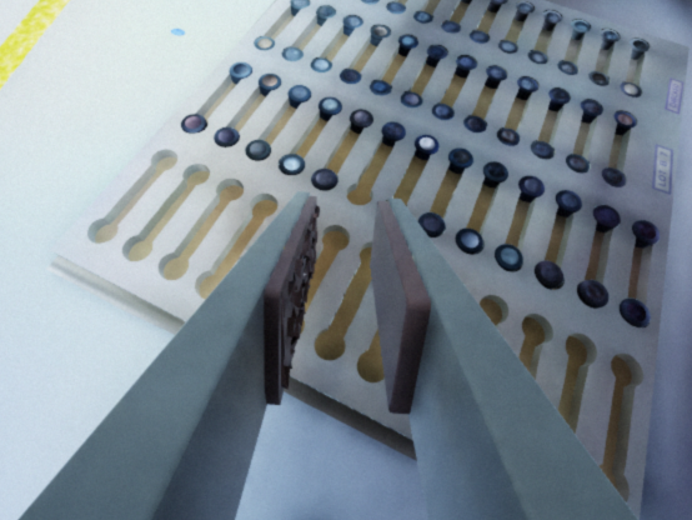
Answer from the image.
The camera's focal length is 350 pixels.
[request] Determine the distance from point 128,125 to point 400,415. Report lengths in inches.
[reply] Best guess: 6.5 in.
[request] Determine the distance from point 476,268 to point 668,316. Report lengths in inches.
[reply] Best guess: 3.0 in.
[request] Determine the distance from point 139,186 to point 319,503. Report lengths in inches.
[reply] Best guess: 5.2 in.
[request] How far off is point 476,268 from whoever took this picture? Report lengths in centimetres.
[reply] About 13.2 cm.
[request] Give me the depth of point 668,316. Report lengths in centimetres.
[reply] Depth: 13.7 cm.
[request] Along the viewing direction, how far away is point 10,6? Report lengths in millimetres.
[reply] It's roughly 180 mm from the lens.
